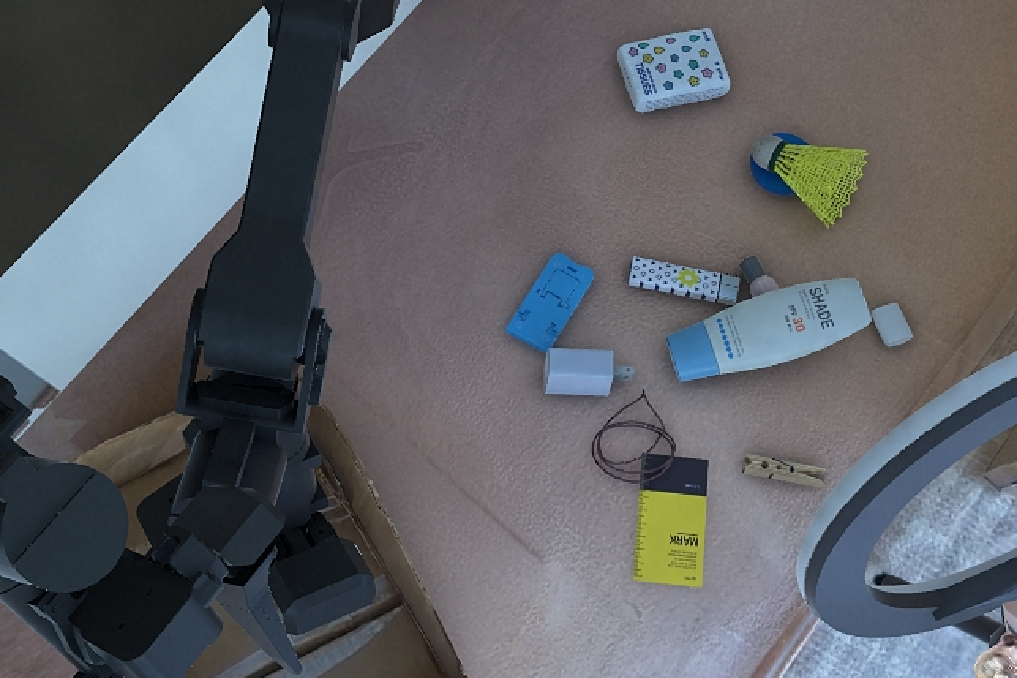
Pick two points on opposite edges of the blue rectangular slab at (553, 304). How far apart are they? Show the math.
True size ≈ 3.7 cm
Edge pixels: (530, 289), (571, 315)
Size in pixels = sqrt((571 - 530)^2 + (315 - 289)^2) = 49 px
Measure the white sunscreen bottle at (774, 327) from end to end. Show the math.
True size ≈ 12.0 cm
Edge pixels: (712, 348), (865, 298)
Size in pixels = sqrt((865 - 712)^2 + (348 - 298)^2) = 161 px
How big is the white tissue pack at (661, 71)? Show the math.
True size ≈ 7.9 cm
Edge pixels: (625, 80), (721, 59)
Size in pixels = sqrt((721 - 625)^2 + (80 - 59)^2) = 98 px
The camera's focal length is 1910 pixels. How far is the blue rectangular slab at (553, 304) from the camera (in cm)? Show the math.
Depth = focal length * true size / size in pixels = 1910 * 3.7 / 49 = 144.2 cm
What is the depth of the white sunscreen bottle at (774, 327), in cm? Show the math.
Depth = focal length * true size / size in pixels = 1910 * 12.0 / 161 = 142.4 cm
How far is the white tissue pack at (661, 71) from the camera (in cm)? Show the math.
Depth = focal length * true size / size in pixels = 1910 * 7.9 / 98 = 154.0 cm
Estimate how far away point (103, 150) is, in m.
2.30
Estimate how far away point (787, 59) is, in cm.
156.5
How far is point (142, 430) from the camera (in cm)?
130.6
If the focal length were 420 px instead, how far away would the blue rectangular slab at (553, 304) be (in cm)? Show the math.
Depth = focal length * true size / size in pixels = 420 * 3.7 / 49 = 31.7 cm
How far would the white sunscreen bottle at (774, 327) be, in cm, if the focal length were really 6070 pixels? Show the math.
Depth = focal length * true size / size in pixels = 6070 * 12.0 / 161 = 452.4 cm
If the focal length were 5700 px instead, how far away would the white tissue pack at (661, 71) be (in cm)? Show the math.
Depth = focal length * true size / size in pixels = 5700 * 7.9 / 98 = 459.5 cm
